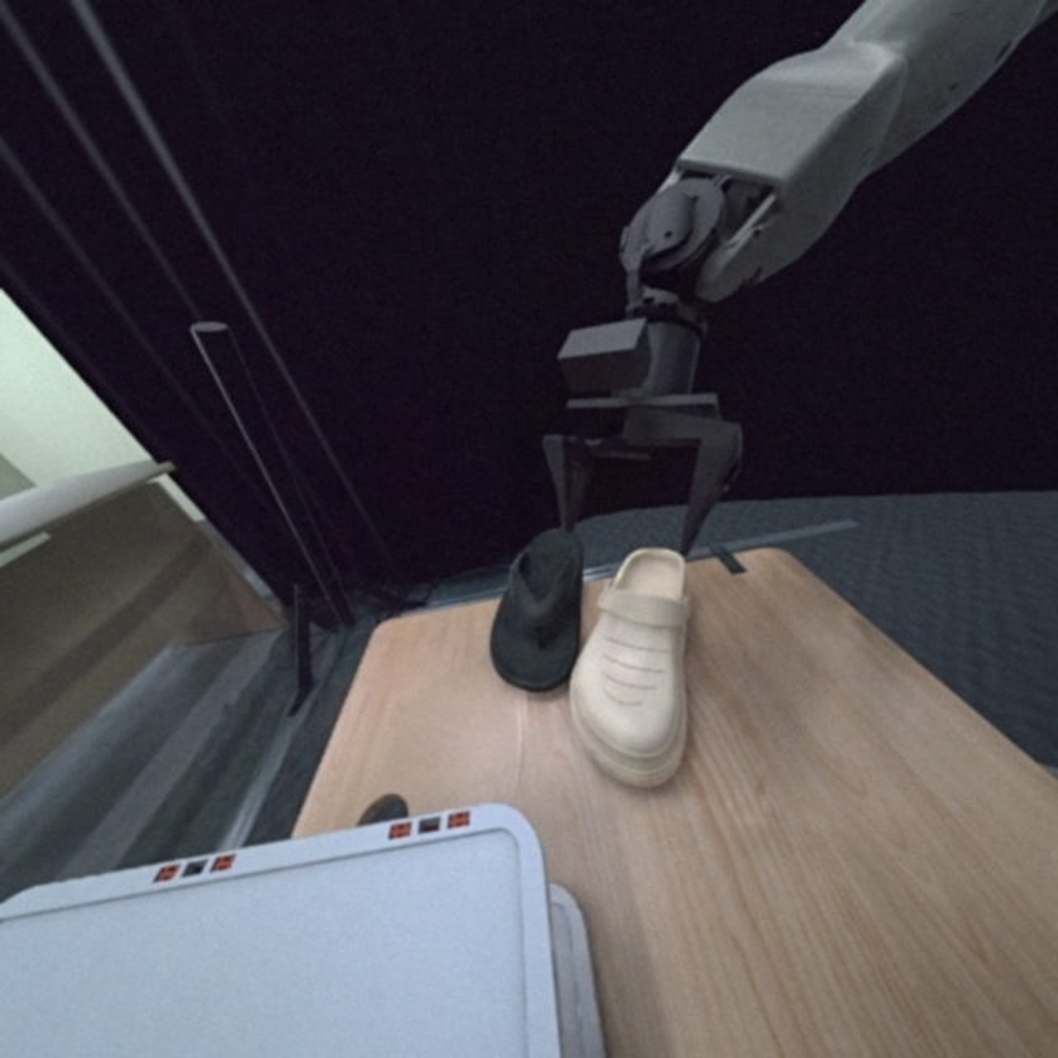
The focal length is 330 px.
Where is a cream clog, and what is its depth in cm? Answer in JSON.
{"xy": [627, 701], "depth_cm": 27.3}
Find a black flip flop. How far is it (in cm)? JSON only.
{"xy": [551, 594], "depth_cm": 39.3}
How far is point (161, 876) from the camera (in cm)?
14.8
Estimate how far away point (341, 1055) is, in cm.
10.2
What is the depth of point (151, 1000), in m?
0.119
